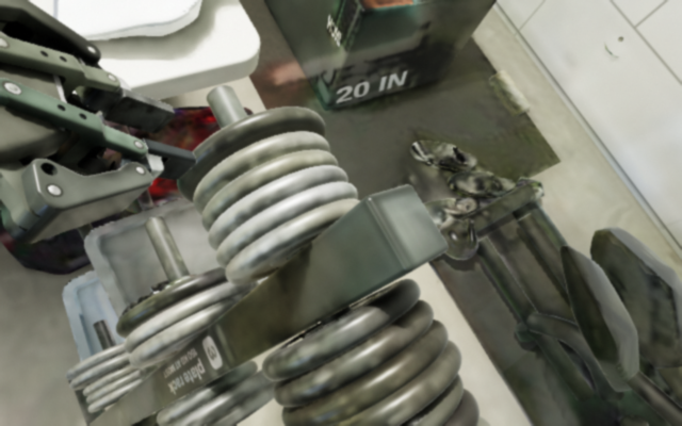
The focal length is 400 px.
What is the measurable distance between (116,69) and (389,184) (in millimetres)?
1195

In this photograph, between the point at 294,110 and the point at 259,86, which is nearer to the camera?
the point at 294,110

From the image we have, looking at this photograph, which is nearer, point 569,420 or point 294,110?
point 294,110

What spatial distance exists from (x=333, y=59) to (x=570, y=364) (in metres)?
1.382

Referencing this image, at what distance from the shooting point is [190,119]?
3.835ft

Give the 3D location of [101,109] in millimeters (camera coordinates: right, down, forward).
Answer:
(-139, -60, 232)

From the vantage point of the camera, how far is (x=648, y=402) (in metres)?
1.041

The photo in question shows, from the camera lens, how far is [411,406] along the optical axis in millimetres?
235

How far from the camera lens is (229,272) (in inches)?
11.31

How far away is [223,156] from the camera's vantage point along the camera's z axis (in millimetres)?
286

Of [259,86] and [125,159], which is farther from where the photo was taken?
[259,86]

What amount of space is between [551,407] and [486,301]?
0.424m

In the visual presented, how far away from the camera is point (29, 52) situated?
0.586 ft

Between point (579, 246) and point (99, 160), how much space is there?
1.971 metres

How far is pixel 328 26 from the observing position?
1400 millimetres

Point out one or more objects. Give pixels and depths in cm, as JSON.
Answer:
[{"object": "weight rack", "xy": [403, 223], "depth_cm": 24.1}, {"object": "barbell plate", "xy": [330, 345], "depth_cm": 24.4}]

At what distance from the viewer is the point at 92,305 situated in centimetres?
101.9

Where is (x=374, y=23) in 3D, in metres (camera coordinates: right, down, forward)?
(0.108, -0.609, 1.287)
